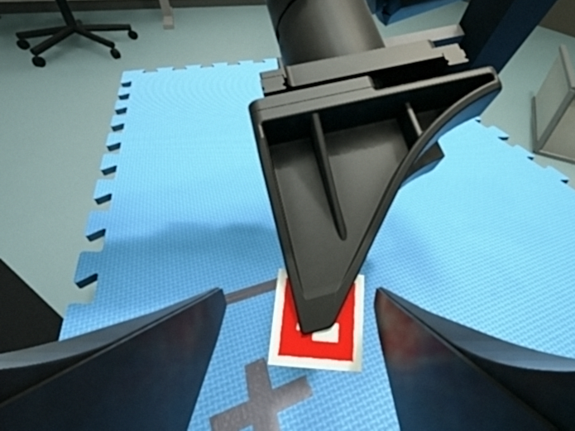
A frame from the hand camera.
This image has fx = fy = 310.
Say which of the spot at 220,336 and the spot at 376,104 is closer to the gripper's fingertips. The spot at 376,104.
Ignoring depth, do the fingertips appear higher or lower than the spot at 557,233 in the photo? Lower.
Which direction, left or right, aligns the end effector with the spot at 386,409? Right.
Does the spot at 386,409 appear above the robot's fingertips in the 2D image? No.
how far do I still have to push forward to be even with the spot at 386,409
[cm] 1.1 cm.
